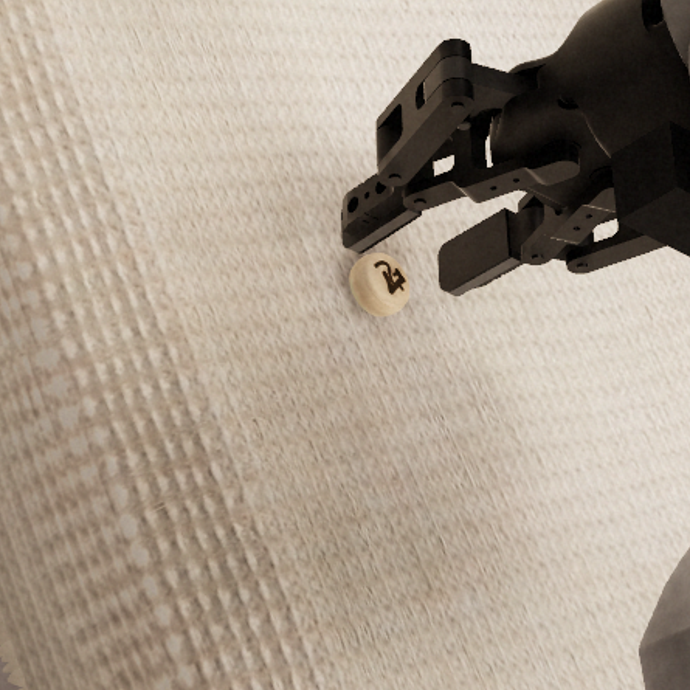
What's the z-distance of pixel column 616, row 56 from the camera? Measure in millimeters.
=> Roughly 731mm from the viewpoint.
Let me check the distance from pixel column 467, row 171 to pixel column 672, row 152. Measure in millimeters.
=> Roughly 118mm.
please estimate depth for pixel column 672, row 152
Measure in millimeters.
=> I'd estimate 682mm.
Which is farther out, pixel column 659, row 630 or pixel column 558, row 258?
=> Pixel column 558, row 258 sits farther back.
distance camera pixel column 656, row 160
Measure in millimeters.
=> Roughly 687mm from the viewpoint.
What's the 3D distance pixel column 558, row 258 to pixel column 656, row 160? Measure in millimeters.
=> They're about 161mm apart.
